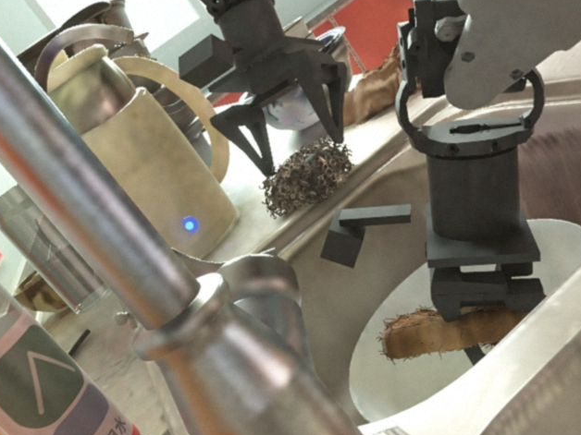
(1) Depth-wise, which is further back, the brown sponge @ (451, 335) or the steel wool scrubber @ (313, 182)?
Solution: steel wool scrubber
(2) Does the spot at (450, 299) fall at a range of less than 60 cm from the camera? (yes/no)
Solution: Yes
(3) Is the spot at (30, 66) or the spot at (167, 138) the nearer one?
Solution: spot at (167, 138)
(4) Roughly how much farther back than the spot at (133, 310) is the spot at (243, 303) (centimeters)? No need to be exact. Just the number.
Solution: 5
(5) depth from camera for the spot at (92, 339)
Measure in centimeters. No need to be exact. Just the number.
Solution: 66
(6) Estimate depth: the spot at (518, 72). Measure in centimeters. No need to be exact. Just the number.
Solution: 34
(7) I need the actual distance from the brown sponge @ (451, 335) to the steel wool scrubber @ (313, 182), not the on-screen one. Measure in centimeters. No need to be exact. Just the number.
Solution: 21
